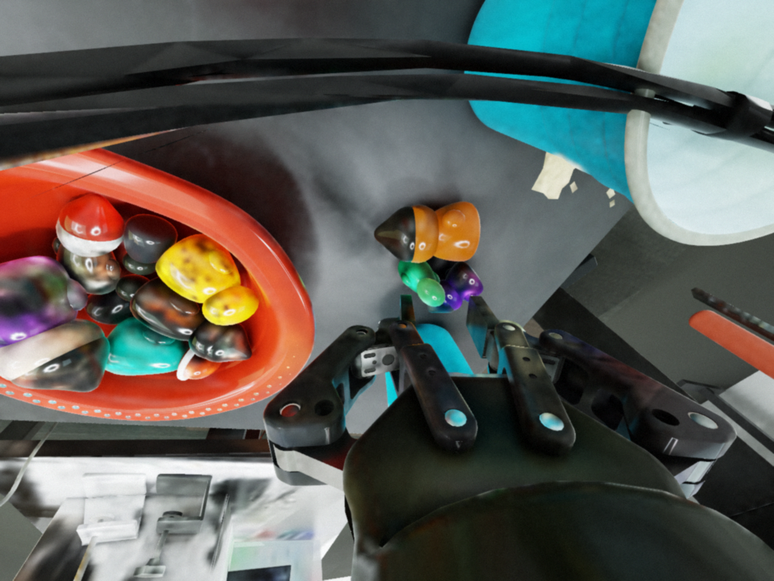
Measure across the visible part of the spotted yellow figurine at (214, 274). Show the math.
Actual size: about 3.2 cm
Edges: (193, 301), (231, 256)
Size in pixels = sqrt((231 - 193)^2 + (301 - 256)^2) = 59 px
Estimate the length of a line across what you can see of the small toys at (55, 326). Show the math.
Actual size: about 6.2 cm
Edges: (55, 259), (55, 389)
Size in pixels = 389 - 259 = 130 px
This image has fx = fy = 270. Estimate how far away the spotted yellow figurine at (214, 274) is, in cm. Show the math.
Distance = focal length * actual size / size in pixels = 270 * 3.2 / 59 = 14.6 cm
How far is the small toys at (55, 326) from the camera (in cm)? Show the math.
Distance = focal length * actual size / size in pixels = 270 * 6.2 / 130 = 12.9 cm
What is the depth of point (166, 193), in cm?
10.2
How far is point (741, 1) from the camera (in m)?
0.086
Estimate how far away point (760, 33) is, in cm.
8.4
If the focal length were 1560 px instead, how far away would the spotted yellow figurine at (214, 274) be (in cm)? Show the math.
Distance = focal length * actual size / size in pixels = 1560 * 3.2 / 59 = 84.6 cm
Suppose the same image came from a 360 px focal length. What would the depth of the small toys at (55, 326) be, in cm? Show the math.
Distance = focal length * actual size / size in pixels = 360 * 6.2 / 130 = 17.2 cm
